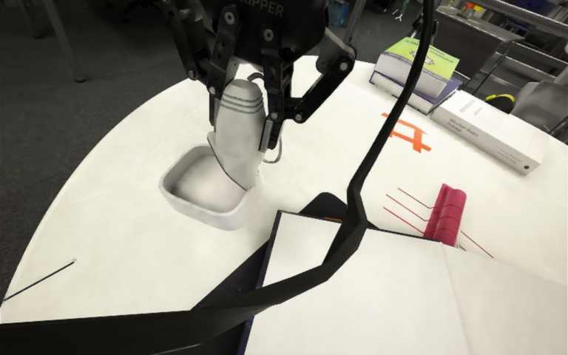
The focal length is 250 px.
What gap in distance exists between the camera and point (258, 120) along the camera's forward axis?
0.200 m

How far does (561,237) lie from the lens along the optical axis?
0.448m

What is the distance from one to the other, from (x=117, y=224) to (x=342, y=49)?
0.304 metres

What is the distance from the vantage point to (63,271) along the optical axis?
255 mm

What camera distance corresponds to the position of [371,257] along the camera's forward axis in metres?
0.287

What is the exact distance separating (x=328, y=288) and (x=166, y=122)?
36.8cm

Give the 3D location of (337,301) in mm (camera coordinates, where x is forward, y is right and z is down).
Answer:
(252, 53, 124)

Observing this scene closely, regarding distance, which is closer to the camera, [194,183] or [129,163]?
[194,183]

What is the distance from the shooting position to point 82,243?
0.908 feet

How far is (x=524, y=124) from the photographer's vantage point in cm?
64.8

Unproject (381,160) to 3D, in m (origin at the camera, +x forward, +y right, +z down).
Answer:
(0.487, 0.187, -0.032)

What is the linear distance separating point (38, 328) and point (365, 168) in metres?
0.104

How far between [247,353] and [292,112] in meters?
0.206

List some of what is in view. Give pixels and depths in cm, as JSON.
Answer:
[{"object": "dark pink tube", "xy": [446, 233], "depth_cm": 36.0}, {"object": "white closed book", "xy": [467, 112], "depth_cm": 62.3}]

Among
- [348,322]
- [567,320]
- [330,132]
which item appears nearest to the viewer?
[348,322]

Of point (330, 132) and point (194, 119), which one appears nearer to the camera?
point (194, 119)

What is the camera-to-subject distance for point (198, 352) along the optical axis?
0.233m

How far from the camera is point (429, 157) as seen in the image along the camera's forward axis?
0.527 m
